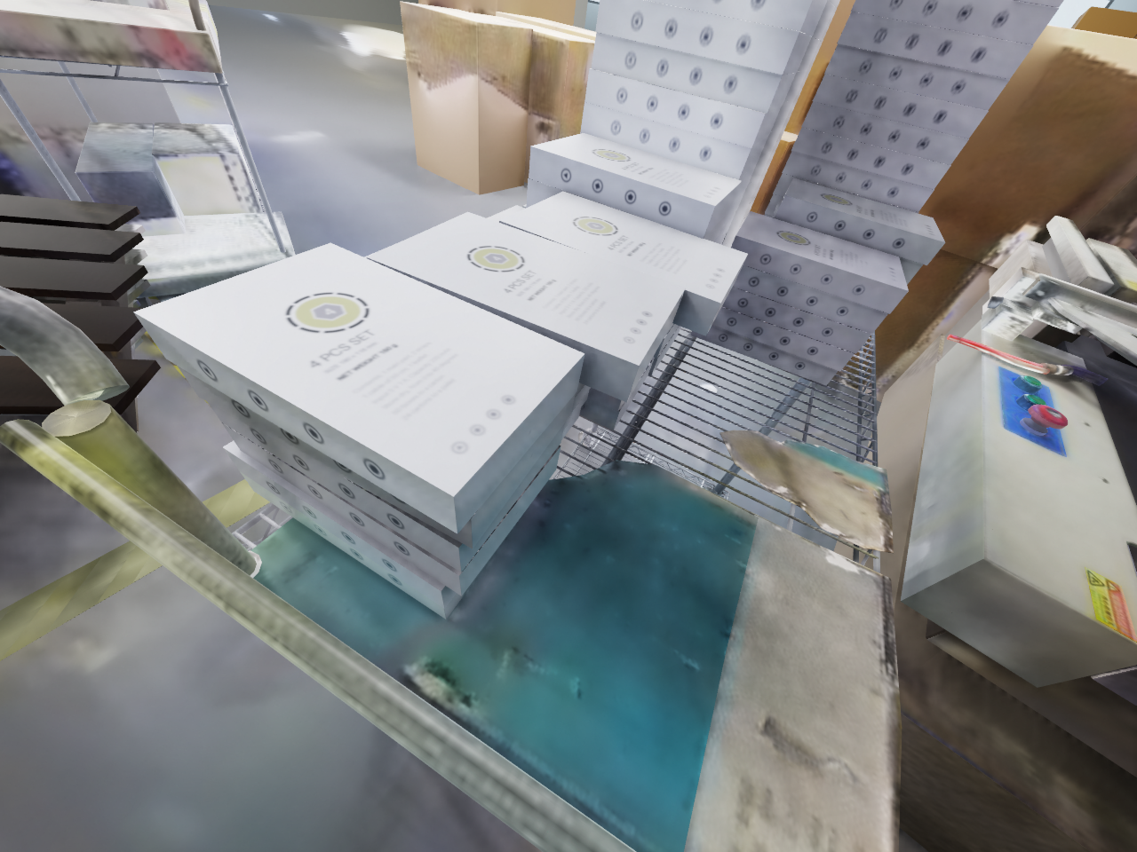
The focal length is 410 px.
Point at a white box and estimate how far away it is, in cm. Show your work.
Position in the image: (687, 264)
Edges: (514, 213), (728, 295)
Span in the image = √((728 - 514)² + (295 - 213)²) = 229 px
Physical span ≈ 19.3 cm
Depth = focal length × physical span / span in the image = 410 × 19.3 / 229 = 34.6 cm
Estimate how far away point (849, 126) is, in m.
0.551
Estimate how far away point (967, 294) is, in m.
1.476
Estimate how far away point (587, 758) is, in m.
0.244
